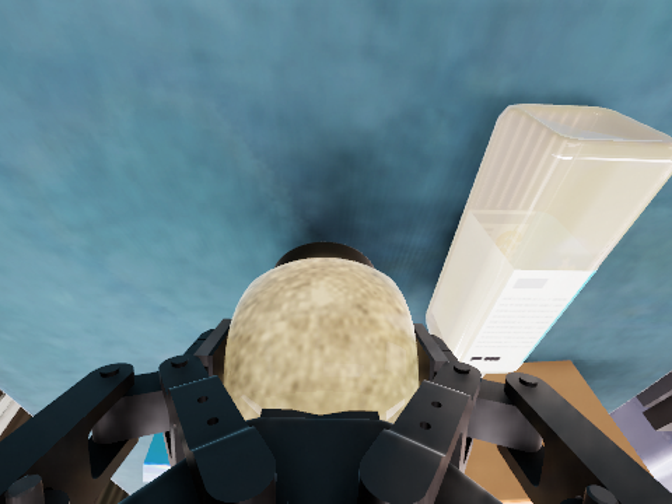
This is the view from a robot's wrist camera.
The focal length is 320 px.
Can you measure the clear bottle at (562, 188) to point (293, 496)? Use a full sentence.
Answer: The actual distance between the clear bottle at (562, 188) and point (293, 496) is close to 14.2 cm.
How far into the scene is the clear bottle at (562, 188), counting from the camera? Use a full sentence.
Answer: The estimated depth of the clear bottle at (562, 188) from the camera is 13.2 cm.
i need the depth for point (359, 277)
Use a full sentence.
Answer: The distance from the camera to point (359, 277) is 13.6 cm.
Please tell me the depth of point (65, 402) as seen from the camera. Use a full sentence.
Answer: Point (65, 402) is at a depth of 8.1 cm.
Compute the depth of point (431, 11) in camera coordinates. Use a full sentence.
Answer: From where the picture was taken, point (431, 11) is about 13.7 cm away.
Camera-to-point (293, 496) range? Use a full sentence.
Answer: Point (293, 496) appears at a camera distance of 6.0 cm.
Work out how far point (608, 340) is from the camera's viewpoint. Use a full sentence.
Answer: From where the picture was taken, point (608, 340) is about 30.3 cm away.
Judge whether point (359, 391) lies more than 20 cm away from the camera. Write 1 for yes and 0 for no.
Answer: 0
